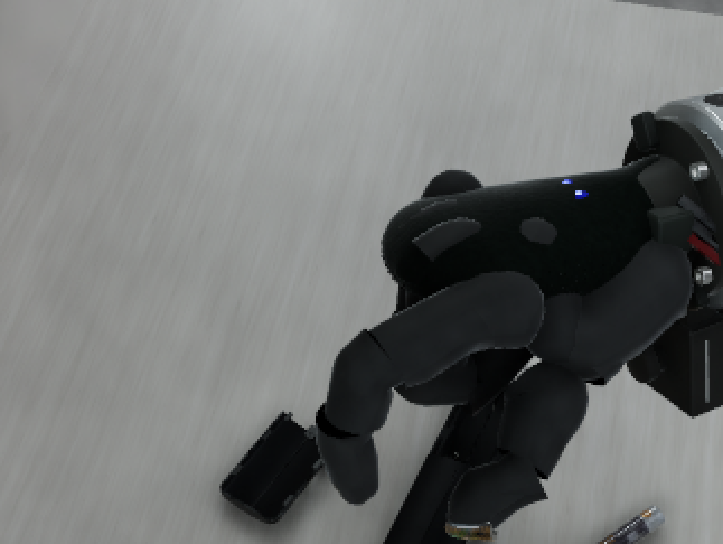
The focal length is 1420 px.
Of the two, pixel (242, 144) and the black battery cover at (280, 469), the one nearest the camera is the black battery cover at (280, 469).
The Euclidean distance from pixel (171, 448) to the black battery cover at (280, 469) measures six centimetres.
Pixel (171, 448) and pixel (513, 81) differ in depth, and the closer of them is pixel (171, 448).
